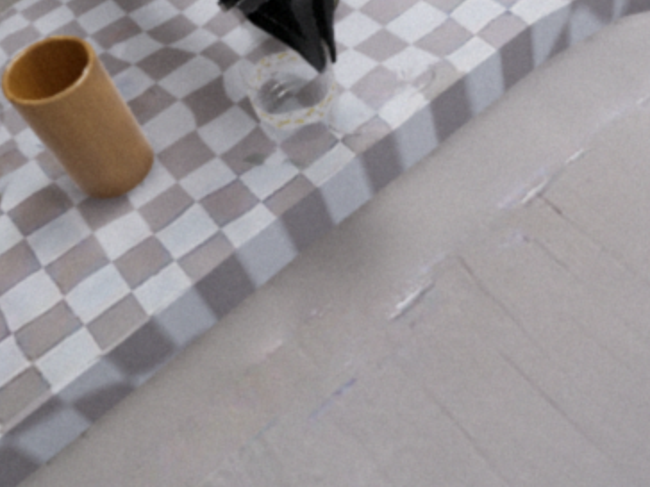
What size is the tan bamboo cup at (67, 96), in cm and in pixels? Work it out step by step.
Real size ≈ 13.6 cm
Endpoints: (28, 46), (138, 185)
Size in the image = √((138 - 28)² + (185 - 46)²) = 177 px
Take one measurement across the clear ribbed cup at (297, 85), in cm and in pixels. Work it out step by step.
Real size ≈ 7.2 cm
Endpoints: (248, 97), (335, 77)
Size in the image = √((335 - 248)² + (97 - 77)²) = 89 px
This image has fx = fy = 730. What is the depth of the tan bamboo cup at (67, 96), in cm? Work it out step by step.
Distance = focal length · real size / size in the image = 730 · 13.6 / 177 = 56.1 cm
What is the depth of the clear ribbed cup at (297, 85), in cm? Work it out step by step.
Distance = focal length · real size / size in the image = 730 · 7.2 / 89 = 59.1 cm
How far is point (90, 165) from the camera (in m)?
0.571
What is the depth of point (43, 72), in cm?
56.6
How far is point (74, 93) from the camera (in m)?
0.518
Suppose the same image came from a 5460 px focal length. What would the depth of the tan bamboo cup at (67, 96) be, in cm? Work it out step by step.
Distance = focal length · real size / size in the image = 5460 · 13.6 / 177 = 419.5 cm
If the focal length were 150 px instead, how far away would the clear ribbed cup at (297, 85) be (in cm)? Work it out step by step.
Distance = focal length · real size / size in the image = 150 · 7.2 / 89 = 12.1 cm
